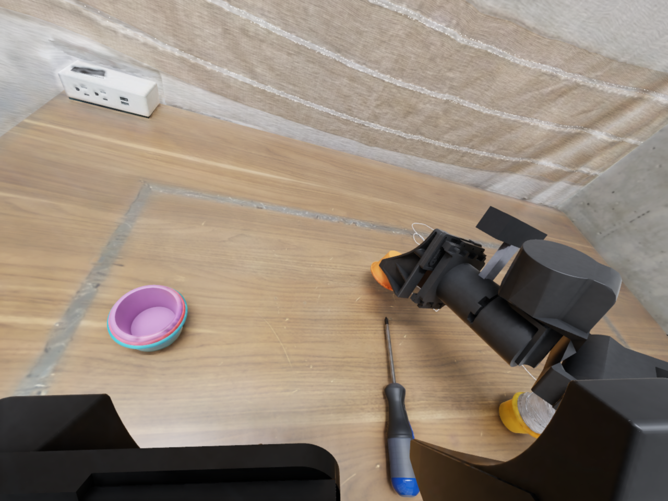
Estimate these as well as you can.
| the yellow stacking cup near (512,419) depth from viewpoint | 37.9cm |
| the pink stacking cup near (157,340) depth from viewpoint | 27.5cm |
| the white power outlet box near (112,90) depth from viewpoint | 50.3cm |
